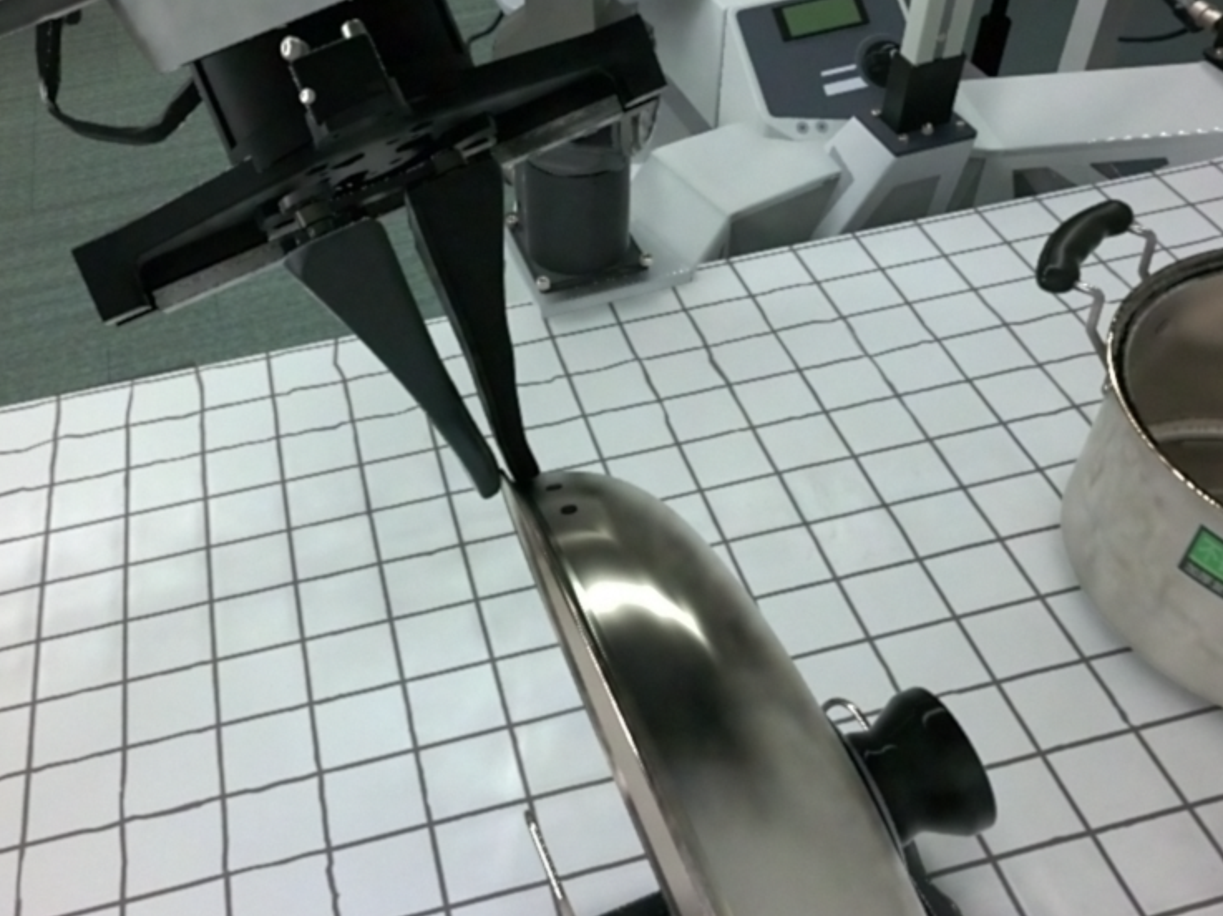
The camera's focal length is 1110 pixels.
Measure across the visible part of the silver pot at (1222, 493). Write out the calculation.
Real size ≈ 21.7 cm
Edges: (1190, 255), (1190, 690)
Size in pixels = 690 - 255 = 435 px
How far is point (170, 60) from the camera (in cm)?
19.1
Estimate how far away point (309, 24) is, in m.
0.237
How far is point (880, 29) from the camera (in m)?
0.975
